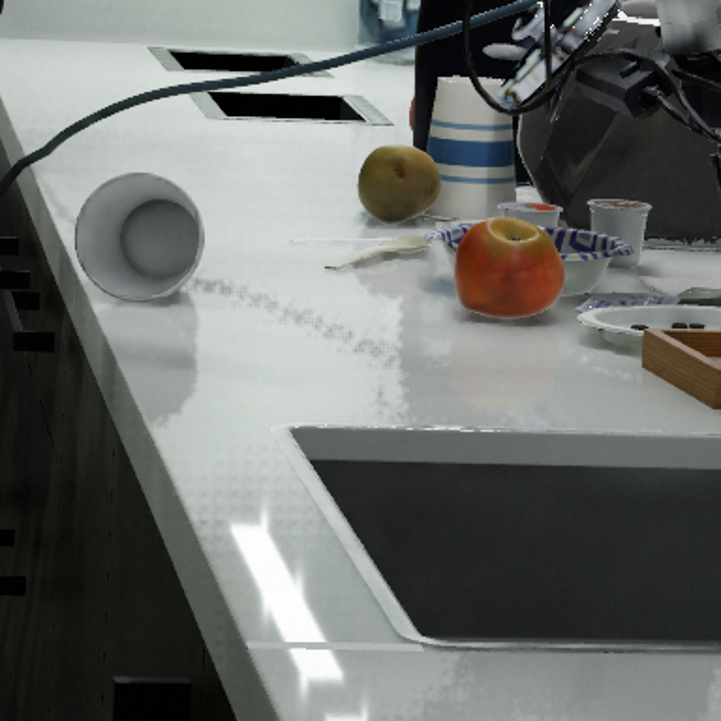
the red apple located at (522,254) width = 7 centimeters
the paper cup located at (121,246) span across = 9 centimeters
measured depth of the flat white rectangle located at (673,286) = 282 centimeters
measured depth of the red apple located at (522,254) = 261 centimeters
